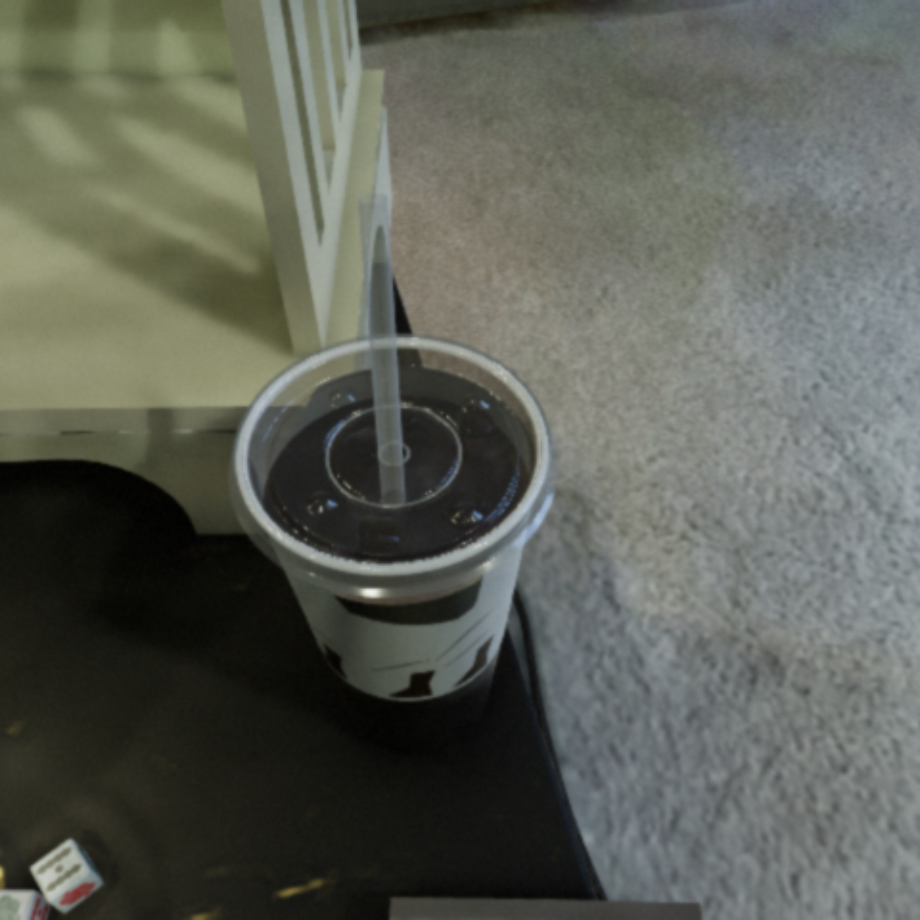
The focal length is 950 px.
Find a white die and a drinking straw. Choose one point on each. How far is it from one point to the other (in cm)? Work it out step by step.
White die: at (71, 865), depth ≈ 32.8 cm
Drinking straw: at (378, 336), depth ≈ 24.9 cm
Gap across the image ≈ 20.9 cm
Depth gap = 32.8 - 24.9 = 7.9 cm
Straight-line distance = √(gap across the image² + depth gap²) = √(20.9² + 7.9²) = 22.3 cm
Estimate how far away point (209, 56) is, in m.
0.523
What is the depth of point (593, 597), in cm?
87.8
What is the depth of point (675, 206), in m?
1.268
